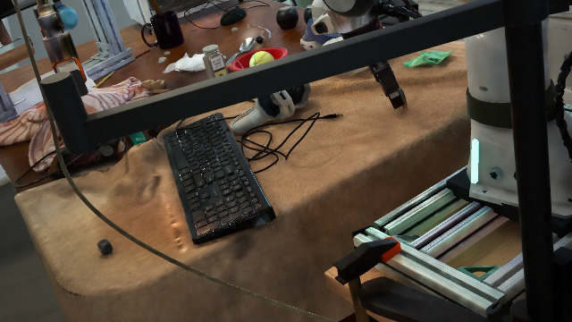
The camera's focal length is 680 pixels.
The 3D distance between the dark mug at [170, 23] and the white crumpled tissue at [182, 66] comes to 0.26 m.
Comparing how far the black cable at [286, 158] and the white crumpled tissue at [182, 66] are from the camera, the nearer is the black cable.
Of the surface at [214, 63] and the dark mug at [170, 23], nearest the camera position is the surface at [214, 63].
